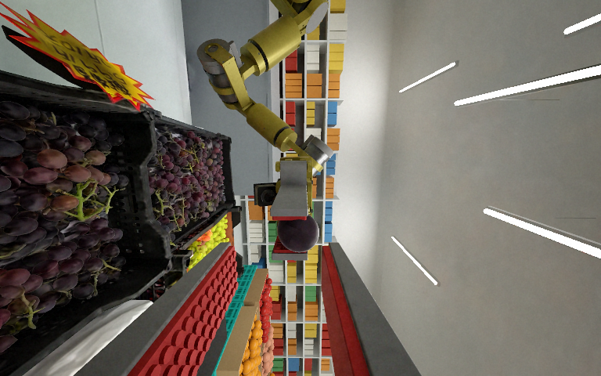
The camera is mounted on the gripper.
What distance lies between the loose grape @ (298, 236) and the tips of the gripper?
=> 31 millimetres.
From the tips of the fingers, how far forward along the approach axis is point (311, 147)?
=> 371 millimetres.
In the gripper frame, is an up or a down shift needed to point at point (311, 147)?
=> Up.
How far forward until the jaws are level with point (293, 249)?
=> 32 millimetres.
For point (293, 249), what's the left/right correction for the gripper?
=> 5 millimetres to the right.
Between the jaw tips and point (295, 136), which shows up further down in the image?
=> The jaw tips.
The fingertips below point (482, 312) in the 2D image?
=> No.
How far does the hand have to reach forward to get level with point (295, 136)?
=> 430 millimetres.
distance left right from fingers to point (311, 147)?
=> 35 millimetres to the right.
